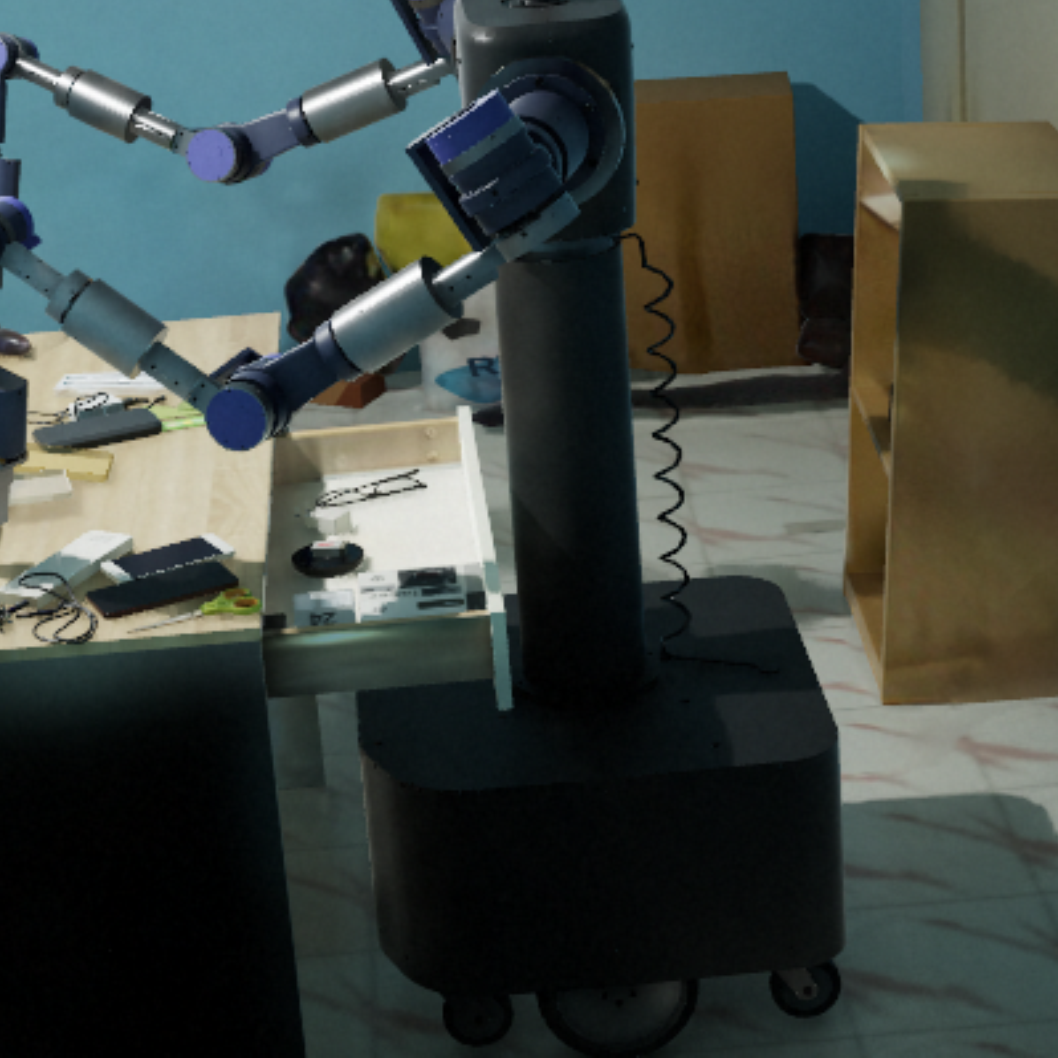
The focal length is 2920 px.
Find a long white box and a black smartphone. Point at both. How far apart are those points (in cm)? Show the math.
Long white box: pixel (91, 547), depth ~ 334.6 cm
Black smartphone: pixel (181, 582), depth ~ 324.1 cm
Difference across the image ~ 11.5 cm
Depth difference = 334.6 - 324.1 = 10.5 cm
Distance = sqrt(difference across the image**2 + depth difference**2) = sqrt(11.5**2 + 10.5**2) = 15.6 cm
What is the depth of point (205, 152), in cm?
399.0
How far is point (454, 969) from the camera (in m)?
3.561
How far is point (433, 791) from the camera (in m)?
3.482
